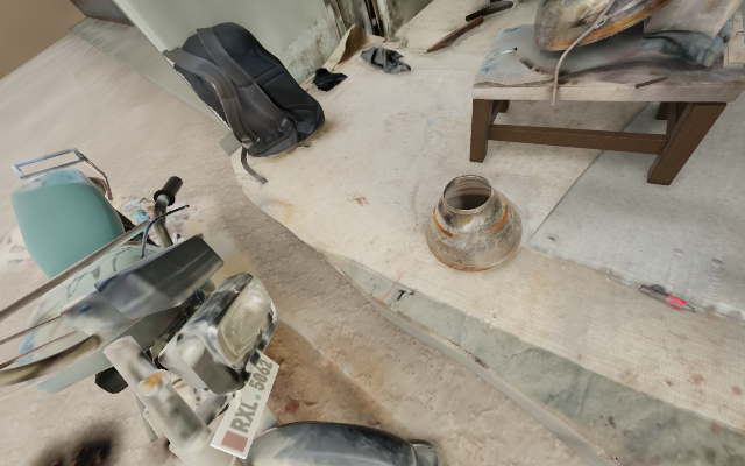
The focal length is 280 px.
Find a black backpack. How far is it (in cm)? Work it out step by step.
Pixel: (281, 125)
Opposite edges: (218, 114), (285, 66)
Size in the image = sqrt((285 - 218)^2 + (114 - 66)^2) = 82 px
Physical size ≈ 33.8 cm
Distance = focal length * physical size / size in the image = 280 * 33.8 / 82 = 115.4 cm
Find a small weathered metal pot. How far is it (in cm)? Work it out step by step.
Pixel: (456, 238)
Opposite edges: (435, 201), (513, 253)
Size in the image = sqrt((513 - 435)^2 + (253 - 201)^2) = 94 px
Physical size ≈ 23.3 cm
Distance = focal length * physical size / size in the image = 280 * 23.3 / 94 = 69.4 cm
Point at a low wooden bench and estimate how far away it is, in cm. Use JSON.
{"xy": [689, 118], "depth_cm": 55.6}
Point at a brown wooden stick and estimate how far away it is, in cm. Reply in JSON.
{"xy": [445, 42], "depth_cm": 132.9}
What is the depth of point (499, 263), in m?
0.695
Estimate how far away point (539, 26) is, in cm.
61.6
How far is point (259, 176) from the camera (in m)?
1.197
